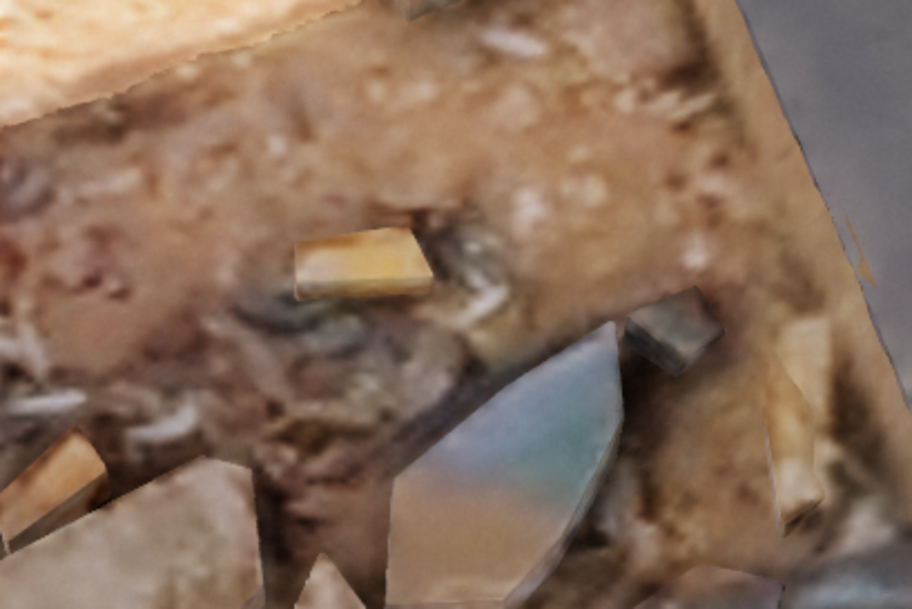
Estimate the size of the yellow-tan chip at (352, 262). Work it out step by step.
True span: about 2.2 cm
Opposite edges: (294, 266), (425, 259)
Apparent span = sqrt((425 - 294)^2 + (266 - 259)^2) = 131 px
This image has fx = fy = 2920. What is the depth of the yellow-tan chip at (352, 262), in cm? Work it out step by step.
Distance from the camera = focal length * true span / apparent span = 2920 * 2.2 / 131 = 49.0 cm
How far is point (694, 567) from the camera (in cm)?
45.2
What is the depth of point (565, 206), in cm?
49.4
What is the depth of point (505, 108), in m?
0.503
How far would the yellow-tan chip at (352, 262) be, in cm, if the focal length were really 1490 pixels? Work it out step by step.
Distance from the camera = focal length * true span / apparent span = 1490 * 2.2 / 131 = 25.0 cm
